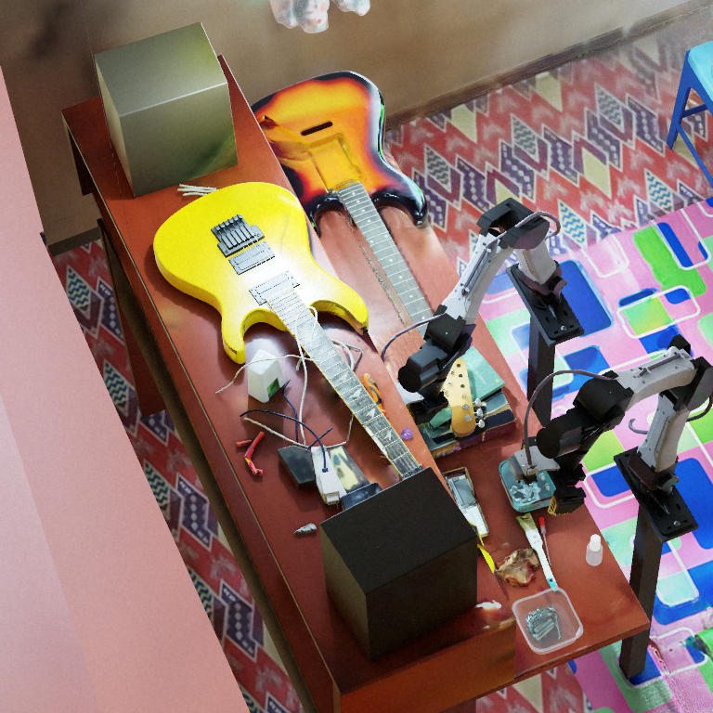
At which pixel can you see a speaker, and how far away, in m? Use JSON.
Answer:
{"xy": [405, 574], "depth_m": 4.011}

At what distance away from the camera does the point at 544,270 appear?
15.567 feet

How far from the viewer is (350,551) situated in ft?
13.24

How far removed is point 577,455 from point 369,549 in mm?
450

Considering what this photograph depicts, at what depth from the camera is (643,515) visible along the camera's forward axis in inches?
186.50

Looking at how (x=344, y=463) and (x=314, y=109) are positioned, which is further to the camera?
(x=314, y=109)

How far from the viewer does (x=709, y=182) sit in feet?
19.59

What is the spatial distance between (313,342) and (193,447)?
588 mm

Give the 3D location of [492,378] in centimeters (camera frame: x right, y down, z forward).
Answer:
(27.5, 4.4, 478.8)

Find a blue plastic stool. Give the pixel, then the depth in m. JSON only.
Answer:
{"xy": [693, 68], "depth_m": 5.829}

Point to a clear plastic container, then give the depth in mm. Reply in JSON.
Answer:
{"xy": [568, 620], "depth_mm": 4537}

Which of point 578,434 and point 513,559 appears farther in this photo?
point 513,559

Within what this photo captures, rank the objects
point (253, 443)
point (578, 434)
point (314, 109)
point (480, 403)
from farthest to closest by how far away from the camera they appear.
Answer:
point (314, 109) → point (480, 403) → point (253, 443) → point (578, 434)

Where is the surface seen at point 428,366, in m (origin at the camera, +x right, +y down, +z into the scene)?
(0.139, 0.019, 4.560)

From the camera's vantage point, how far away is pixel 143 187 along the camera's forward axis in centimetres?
476.6

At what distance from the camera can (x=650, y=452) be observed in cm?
450.1

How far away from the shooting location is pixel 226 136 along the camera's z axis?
4.73 meters

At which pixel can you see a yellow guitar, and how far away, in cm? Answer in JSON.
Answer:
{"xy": [199, 232], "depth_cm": 468.0}

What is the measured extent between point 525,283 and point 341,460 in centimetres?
72.1

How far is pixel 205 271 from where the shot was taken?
4.63 metres

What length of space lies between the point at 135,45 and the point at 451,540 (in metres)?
1.26
